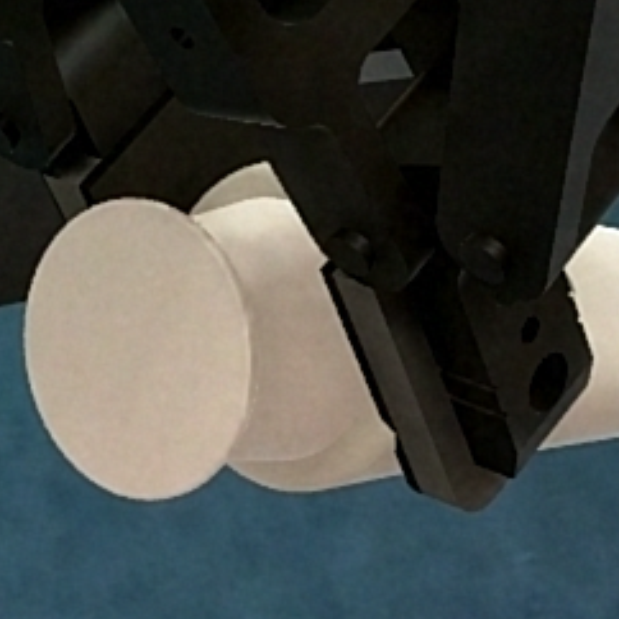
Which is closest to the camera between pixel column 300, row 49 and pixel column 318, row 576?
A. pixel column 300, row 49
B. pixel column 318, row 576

A

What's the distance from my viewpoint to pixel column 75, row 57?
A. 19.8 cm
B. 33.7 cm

B

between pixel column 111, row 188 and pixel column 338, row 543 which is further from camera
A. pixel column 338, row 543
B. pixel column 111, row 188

A

